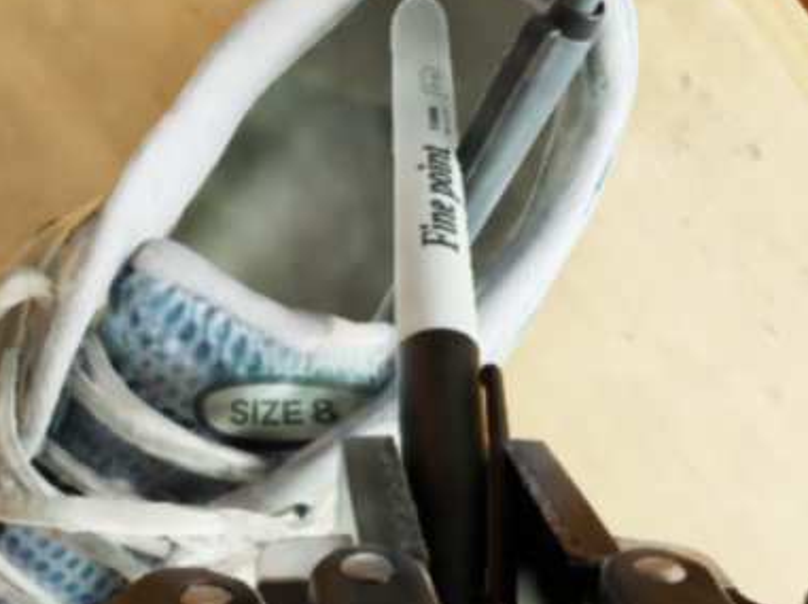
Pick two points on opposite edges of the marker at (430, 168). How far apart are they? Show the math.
Actual size ≈ 1.1 cm
Opposite edges: (394, 170), (460, 168)
Apparent size = sqrt((460 - 394)^2 + (170 - 168)^2) = 66 px
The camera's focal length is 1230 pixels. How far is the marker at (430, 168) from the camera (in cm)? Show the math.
Distance = focal length * actual size / apparent size = 1230 * 1.1 / 66 = 20.5 cm
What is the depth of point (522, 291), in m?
0.22
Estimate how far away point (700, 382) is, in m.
0.30
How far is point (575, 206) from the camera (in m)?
0.21
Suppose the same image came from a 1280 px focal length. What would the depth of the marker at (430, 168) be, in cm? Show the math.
Distance = focal length * actual size / apparent size = 1280 * 1.1 / 66 = 21.3 cm
